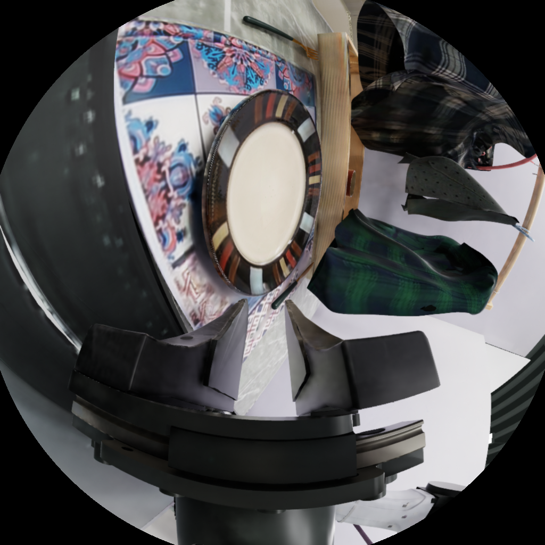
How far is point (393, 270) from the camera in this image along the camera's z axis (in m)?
0.283

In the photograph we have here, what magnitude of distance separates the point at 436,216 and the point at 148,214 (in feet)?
1.241

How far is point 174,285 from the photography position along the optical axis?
5.67 inches

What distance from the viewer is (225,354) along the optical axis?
86 millimetres

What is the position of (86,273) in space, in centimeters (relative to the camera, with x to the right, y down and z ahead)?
(-10.6, 0.0, 7.8)

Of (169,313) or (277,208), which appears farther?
(277,208)

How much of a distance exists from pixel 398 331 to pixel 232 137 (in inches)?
33.29

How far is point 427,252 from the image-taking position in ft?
1.460

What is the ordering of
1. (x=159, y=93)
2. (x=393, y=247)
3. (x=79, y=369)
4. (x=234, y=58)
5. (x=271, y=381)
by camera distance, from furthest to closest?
1. (x=271, y=381)
2. (x=393, y=247)
3. (x=234, y=58)
4. (x=159, y=93)
5. (x=79, y=369)

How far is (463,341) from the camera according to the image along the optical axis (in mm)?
561

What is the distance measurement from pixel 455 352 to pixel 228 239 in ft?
3.139

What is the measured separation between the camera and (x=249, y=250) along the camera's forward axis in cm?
20.3

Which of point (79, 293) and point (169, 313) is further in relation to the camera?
point (169, 313)

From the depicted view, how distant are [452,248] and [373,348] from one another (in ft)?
1.968

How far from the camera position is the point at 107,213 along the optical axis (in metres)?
0.081

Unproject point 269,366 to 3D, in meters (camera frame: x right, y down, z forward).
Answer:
(-0.008, 0.227, 0.443)

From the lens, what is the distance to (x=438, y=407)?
15.26 inches
